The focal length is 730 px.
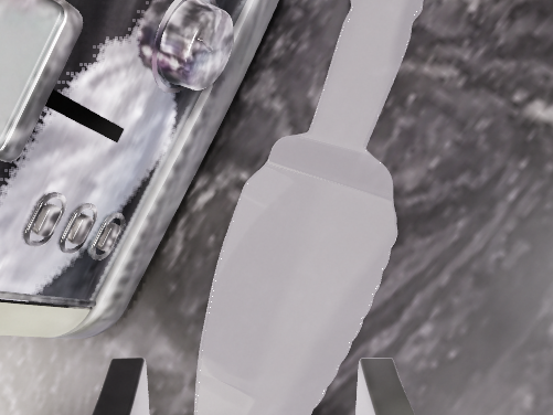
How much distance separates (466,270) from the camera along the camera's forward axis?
0.805 ft

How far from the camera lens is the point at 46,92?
0.14 m

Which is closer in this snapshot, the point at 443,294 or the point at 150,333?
the point at 443,294

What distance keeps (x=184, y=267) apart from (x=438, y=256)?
92 millimetres

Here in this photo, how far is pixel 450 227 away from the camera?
249 mm

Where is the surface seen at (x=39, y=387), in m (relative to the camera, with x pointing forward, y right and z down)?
(0.279, -0.093, 0.071)

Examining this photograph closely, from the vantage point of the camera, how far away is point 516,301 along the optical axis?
24.0 centimetres

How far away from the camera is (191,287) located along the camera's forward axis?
0.27 m

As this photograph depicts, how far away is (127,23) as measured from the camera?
198 mm

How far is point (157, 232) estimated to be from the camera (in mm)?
257

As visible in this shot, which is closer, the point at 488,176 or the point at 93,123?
the point at 93,123

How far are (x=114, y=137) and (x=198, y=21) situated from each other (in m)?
0.04

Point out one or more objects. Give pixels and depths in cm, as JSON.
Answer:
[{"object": "grey utensil", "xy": [343, 238], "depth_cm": 25.4}]

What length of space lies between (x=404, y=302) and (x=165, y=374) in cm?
9.2

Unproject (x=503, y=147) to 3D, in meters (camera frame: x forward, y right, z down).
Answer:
(0.249, 0.076, -0.020)

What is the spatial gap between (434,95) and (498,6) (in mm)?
37

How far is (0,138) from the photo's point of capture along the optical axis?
0.456 feet

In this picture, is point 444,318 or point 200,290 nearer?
point 444,318
